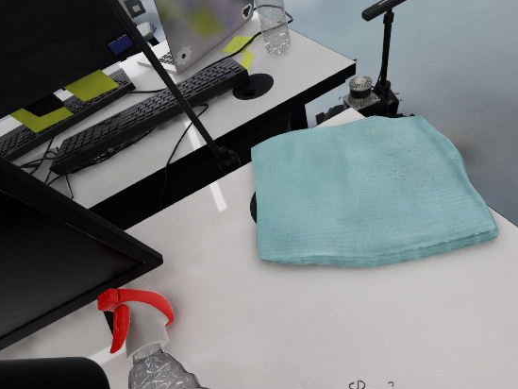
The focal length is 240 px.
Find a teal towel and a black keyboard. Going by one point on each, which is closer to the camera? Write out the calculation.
Teal towel: at (376, 163), depth ≈ 31.0 cm
Black keyboard: at (125, 130), depth ≈ 48.2 cm
Comparison: 31.0 < 48.2
Answer: teal towel
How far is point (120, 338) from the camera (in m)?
0.21
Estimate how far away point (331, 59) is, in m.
0.50
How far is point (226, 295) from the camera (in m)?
0.28
